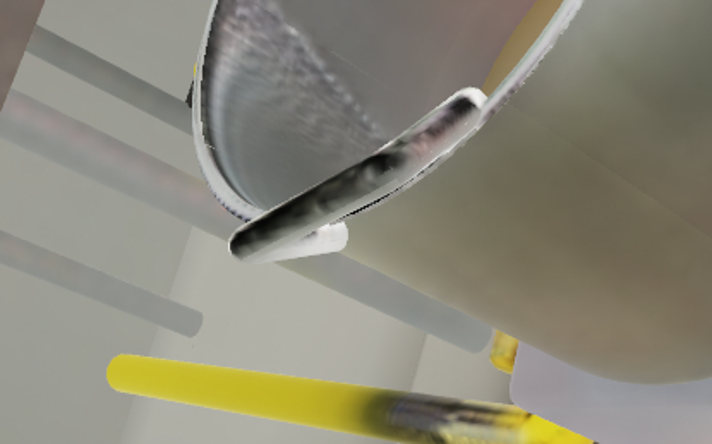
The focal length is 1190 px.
> How much distance separates the camera from the surface at (x=591, y=294)?
[A] 131.9 cm
[B] 52.0 cm
[C] 82.8 cm
B
> Need depth of the surface at (x=280, y=167) from the camera.
[A] 62.2 cm
[B] 35.7 cm
A
> Estimate the distance between the camera and the surface at (x=627, y=74).
[A] 209.0 cm
[B] 95.7 cm
[C] 43.8 cm
[D] 456.7 cm
C
> If I'm looking through this camera, how far away is the surface at (x=711, y=420)?
[A] 63.9 cm
[B] 154.0 cm
[C] 99.2 cm
[D] 41.1 cm
A
> the depth at the surface at (x=151, y=108)?
[A] 78.5 cm
[B] 158.4 cm
B
